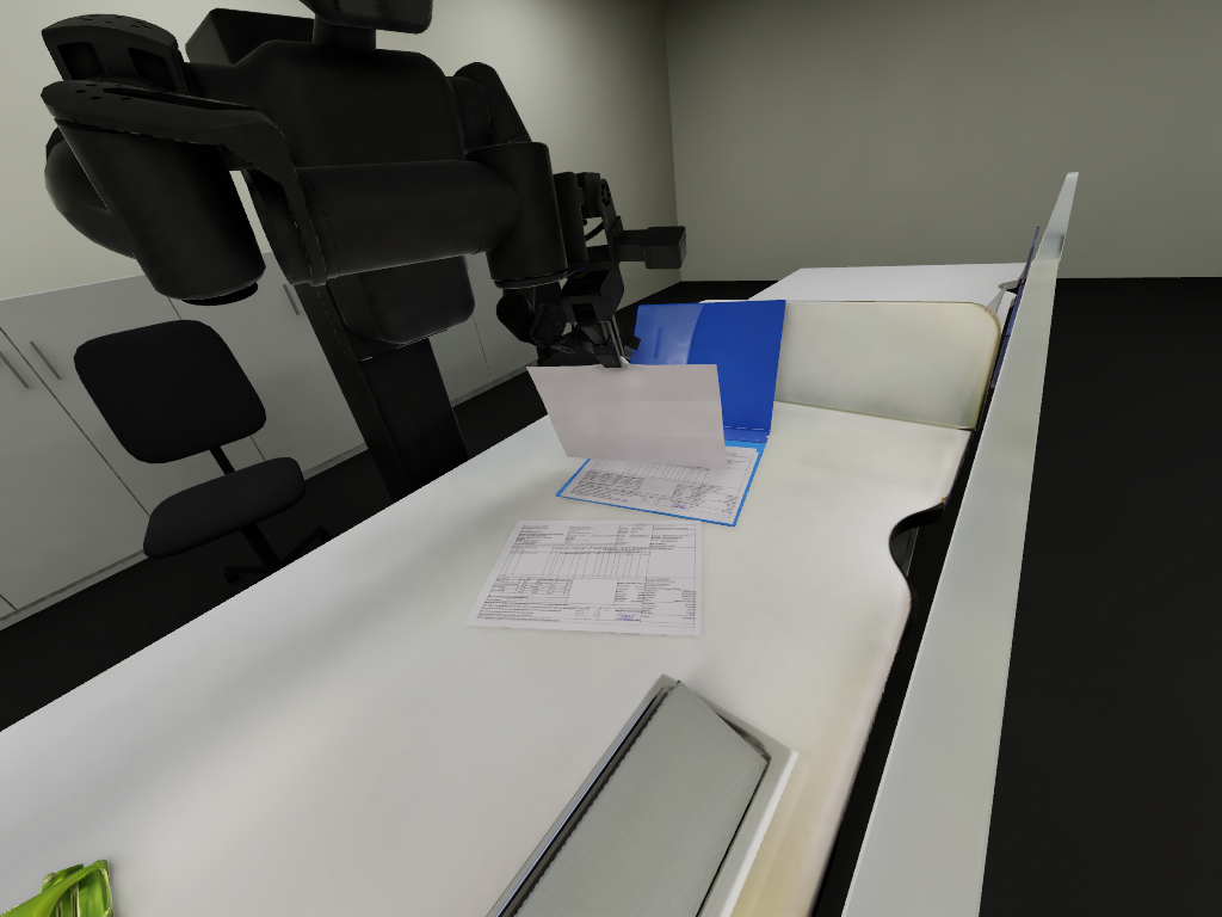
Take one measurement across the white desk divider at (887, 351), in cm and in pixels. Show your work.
Physical size ≈ 21.3 cm
Endpoints: (878, 414), (896, 300)
Size in pixels = √((896 - 878)² + (414 - 300)²) = 115 px
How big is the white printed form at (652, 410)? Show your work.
Physical size ≈ 29.4 cm
Endpoints: (544, 402), (721, 416)
Size in pixels = √((721 - 544)² + (416 - 402)²) = 178 px
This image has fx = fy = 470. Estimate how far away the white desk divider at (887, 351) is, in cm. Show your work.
Depth = focal length × physical size / size in pixels = 470 × 21.3 / 115 = 87.1 cm
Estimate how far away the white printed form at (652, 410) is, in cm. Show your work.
Depth = focal length × physical size / size in pixels = 470 × 29.4 / 178 = 77.6 cm
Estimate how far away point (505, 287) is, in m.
0.460
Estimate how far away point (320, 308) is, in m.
0.862
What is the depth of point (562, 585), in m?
0.631
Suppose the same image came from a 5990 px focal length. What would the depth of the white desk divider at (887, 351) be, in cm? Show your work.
Depth = focal length × physical size / size in pixels = 5990 × 21.3 / 115 = 1109.5 cm
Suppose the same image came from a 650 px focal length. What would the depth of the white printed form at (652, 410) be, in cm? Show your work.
Depth = focal length × physical size / size in pixels = 650 × 29.4 / 178 = 107.4 cm
